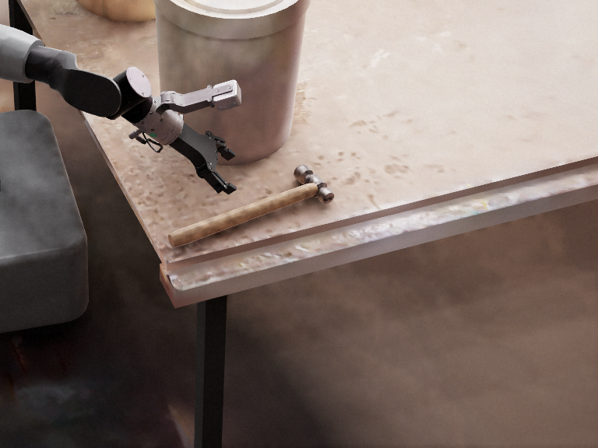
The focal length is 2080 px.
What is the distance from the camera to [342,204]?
365.0cm

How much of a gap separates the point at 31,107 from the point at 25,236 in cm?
58.9

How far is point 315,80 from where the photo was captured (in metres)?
3.90

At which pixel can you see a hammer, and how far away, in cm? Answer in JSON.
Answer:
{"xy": [249, 213], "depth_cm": 358.1}

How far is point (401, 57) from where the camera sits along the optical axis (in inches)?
156.12

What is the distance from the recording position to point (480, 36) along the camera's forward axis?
4.03 m

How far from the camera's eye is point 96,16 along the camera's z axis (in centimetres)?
401.4

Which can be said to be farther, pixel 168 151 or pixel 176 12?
pixel 168 151

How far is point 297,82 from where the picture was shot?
153.31 inches

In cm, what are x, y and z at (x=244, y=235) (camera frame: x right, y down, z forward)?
(-9.3, 1.9, 357.8)

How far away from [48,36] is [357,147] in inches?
25.70

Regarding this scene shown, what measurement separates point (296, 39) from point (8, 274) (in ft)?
3.05

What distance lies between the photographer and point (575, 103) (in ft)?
12.76

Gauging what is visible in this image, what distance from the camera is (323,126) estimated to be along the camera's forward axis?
12.480ft

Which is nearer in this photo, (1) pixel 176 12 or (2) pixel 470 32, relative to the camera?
(1) pixel 176 12

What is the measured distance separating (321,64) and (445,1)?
0.33m

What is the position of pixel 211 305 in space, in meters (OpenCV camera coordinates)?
(-0.154, 0.143, 3.649)

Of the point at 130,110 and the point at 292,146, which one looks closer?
the point at 130,110
